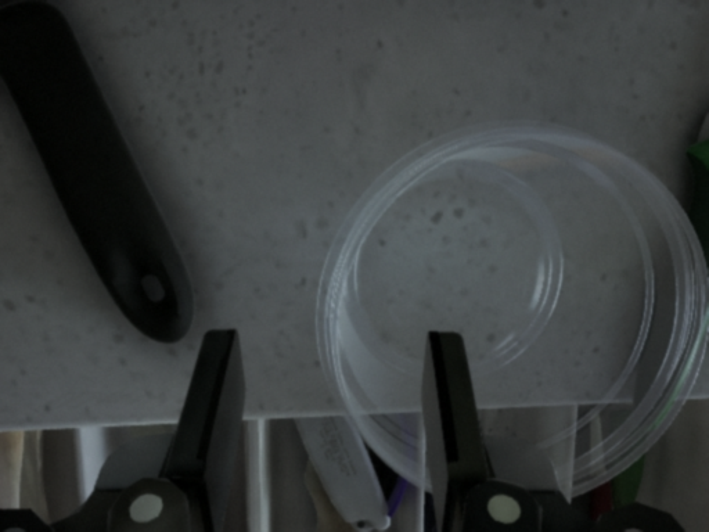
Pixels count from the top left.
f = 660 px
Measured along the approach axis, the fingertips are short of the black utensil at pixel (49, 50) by 10.0 centimetres.
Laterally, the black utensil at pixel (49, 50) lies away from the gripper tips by 9.1 centimetres to the left.
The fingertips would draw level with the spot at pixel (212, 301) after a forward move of 8.3 centimetres.
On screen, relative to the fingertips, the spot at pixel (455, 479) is lower.
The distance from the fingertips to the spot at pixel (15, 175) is 14.8 centimetres.
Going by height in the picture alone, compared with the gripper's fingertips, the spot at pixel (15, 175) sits higher.
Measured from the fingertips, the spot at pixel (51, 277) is 13.8 centimetres away.
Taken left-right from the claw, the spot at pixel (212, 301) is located 4.8 centimetres to the left.
